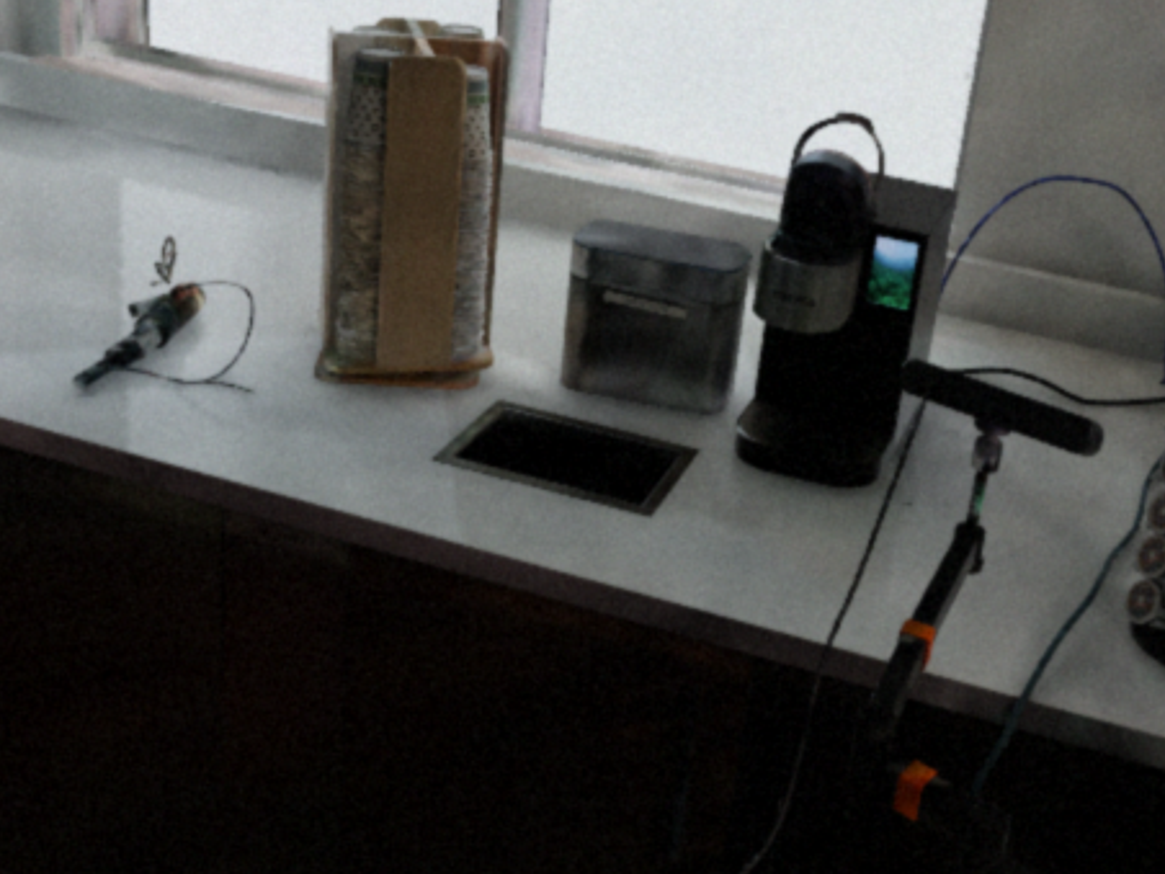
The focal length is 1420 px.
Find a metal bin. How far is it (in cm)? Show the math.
Position in the image: (622, 357)
Edge pixels: (567, 305), (741, 329)
Span in pixels = √((741 − 567)² + (329 − 305)²) = 176 px
Actual span ≈ 24.3 cm
Distance = focal length × actual span / span in pixels = 1420 × 24.3 / 176 = 196.1 cm
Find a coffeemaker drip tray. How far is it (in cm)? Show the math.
Position in the image: (774, 439)
Edge pixels: (737, 430), (883, 466)
Span in pixels = √((883 − 737)² + (466 − 430)²) = 150 px
Actual span ≈ 19.8 cm
Distance = focal length × actual span / span in pixels = 1420 × 19.8 / 150 = 187.4 cm
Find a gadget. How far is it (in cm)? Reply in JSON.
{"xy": [181, 310], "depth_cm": 198.7}
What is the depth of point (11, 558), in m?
1.805
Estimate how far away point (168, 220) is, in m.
2.394
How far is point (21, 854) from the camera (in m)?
1.963
